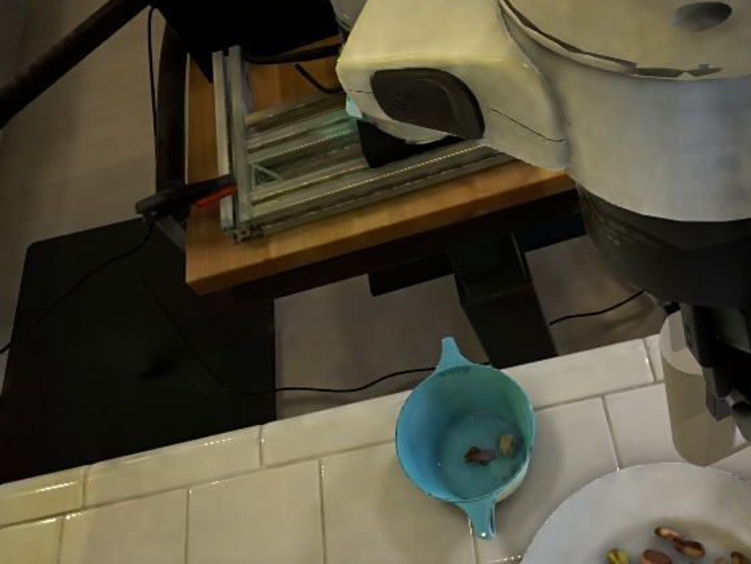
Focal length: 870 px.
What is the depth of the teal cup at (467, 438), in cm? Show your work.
Physical span ≈ 9.7 cm
Endpoints: (432, 496), (507, 375)
Span in the image = √((507 − 432)² + (496 − 375)²) = 142 px
Distance from the camera = focal length × physical span / span in the image = 870 × 9.7 / 142 = 59.4 cm
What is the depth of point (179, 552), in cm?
67.1
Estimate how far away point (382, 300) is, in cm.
185.2
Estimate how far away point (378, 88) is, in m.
0.21
